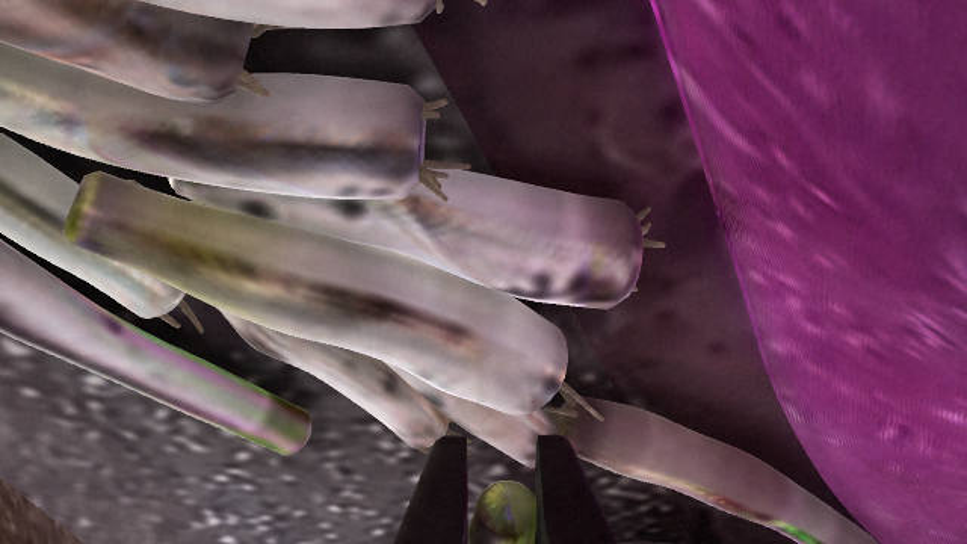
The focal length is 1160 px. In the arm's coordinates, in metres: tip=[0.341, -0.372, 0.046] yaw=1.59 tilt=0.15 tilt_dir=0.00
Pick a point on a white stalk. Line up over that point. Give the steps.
White stalk: pixel (201, 386)
Going straight down, the gripper lands at: (500, 344)
Error right in the image ≈ -0.040 m
Error up in the image ≈ -0.018 m
Image right, in the arm's axes = (cos(yaw), sin(yaw)) = (cos(1.59), sin(1.59)) = (-0.019, 1.000)
Image up, in the arm's axes = (-sin(yaw), cos(yaw)) = (-1.000, -0.019)
Move = error right × image right + error up × image up = -0.040 × (-0.019, 1.000) + (-0.018) × (-1.000, -0.019) = (0.019, -0.040) m
Goal = tip + move = (0.341, -0.372) + (0.019, -0.040) = (0.360, -0.412) m
Distance to move = √(0.019² + (-0.040)²) = 0.044 m
Lined up before moving (within 0.02 m)? 0.044 ≥ 0.02, so no
